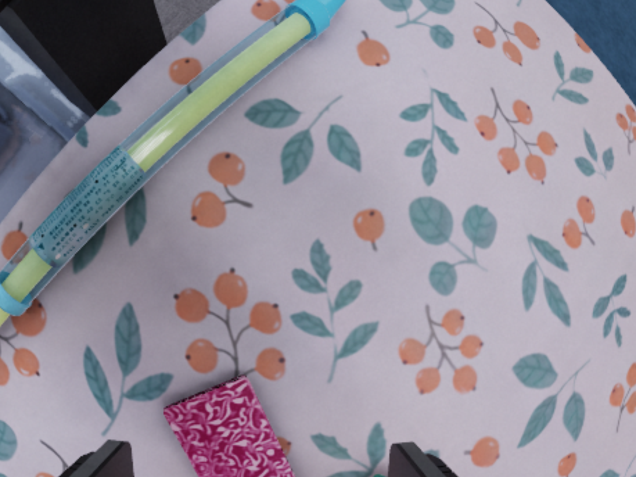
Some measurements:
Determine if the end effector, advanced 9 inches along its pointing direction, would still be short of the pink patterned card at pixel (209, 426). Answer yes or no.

No.

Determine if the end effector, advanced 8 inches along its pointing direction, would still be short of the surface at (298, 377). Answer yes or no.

No.

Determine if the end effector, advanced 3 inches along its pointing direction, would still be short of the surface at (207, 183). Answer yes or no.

Yes.

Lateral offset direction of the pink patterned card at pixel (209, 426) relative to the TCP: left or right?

Left for the pink patterned card at pixel (209, 426).

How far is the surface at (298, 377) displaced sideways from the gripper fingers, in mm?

Around 22 millimetres right.

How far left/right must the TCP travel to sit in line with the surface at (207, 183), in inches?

Should be 1.4 inches left.

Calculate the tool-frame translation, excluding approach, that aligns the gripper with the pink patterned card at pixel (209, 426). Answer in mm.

You'd move 33 millimetres left and 27 millimetres down.

